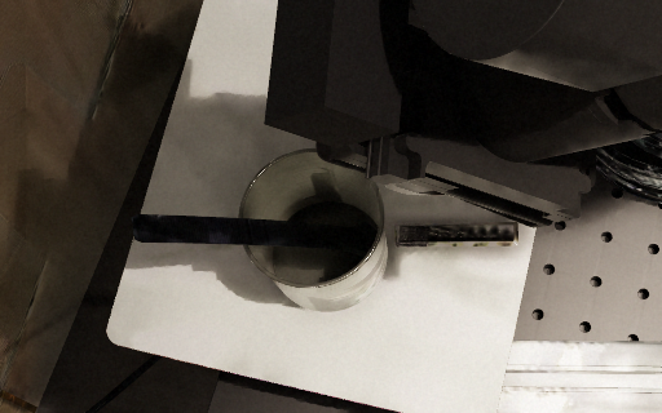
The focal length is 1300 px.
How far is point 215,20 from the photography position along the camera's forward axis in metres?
0.699

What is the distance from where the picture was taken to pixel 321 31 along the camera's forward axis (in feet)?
1.080

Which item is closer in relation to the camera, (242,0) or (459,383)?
(459,383)

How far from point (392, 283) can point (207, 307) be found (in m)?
0.094

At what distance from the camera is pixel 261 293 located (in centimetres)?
65.4

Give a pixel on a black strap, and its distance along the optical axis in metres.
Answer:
(163, 234), 0.555 metres

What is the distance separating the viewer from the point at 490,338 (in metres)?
0.634

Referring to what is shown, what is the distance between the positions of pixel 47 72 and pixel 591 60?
1047 mm

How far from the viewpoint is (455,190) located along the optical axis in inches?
16.73

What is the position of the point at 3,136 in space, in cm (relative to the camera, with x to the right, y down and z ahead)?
(-31.0, -6.7, 122.8)

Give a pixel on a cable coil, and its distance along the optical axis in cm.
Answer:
(639,168), 68.3 cm

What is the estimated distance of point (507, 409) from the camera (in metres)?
0.633

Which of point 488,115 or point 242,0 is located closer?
point 488,115

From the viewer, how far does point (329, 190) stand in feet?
2.107

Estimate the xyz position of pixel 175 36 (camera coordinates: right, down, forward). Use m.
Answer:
(-0.199, -0.217, 1.656)

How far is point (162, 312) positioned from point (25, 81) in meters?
0.641

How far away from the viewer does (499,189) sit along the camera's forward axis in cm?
40.9

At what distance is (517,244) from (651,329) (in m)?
0.095
